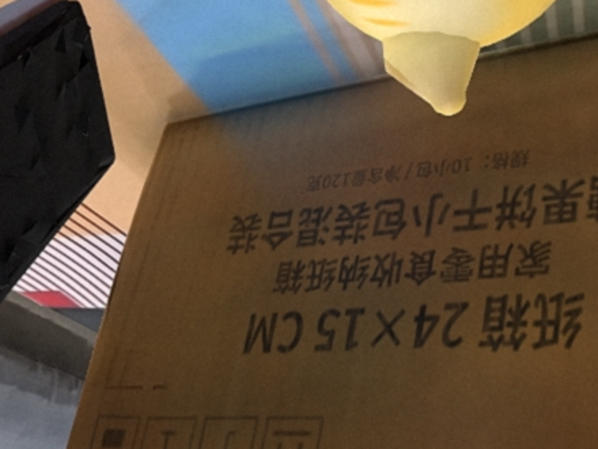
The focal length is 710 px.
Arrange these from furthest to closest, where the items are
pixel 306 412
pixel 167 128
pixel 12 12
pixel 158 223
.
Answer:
1. pixel 167 128
2. pixel 158 223
3. pixel 306 412
4. pixel 12 12

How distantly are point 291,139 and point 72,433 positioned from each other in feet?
0.392

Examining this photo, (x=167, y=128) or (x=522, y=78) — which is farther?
(x=167, y=128)

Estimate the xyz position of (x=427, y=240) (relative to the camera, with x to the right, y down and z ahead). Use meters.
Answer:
(0.038, 0.005, 0.208)

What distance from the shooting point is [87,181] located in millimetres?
95

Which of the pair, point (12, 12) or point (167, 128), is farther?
point (167, 128)

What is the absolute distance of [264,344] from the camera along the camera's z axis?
0.220 meters

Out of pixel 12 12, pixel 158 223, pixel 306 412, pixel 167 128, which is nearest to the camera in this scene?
pixel 12 12

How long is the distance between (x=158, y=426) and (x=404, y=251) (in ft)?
0.296

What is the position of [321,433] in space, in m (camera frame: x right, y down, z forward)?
(0.007, 0.056, 0.196)

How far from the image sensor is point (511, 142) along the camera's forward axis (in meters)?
0.209

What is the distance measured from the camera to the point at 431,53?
116 mm

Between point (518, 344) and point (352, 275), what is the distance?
5.7 cm

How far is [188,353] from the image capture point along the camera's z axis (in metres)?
0.233

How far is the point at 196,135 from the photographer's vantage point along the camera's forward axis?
28.8cm

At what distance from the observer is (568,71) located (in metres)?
0.211

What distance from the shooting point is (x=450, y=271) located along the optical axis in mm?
199

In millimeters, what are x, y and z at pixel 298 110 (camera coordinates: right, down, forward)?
(1, -42, 265)

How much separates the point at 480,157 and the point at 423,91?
98mm

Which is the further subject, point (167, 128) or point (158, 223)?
point (167, 128)

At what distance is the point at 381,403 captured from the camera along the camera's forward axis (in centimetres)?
19.0

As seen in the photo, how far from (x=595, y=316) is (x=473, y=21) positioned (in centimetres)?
9.4

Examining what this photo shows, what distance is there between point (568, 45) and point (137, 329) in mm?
170
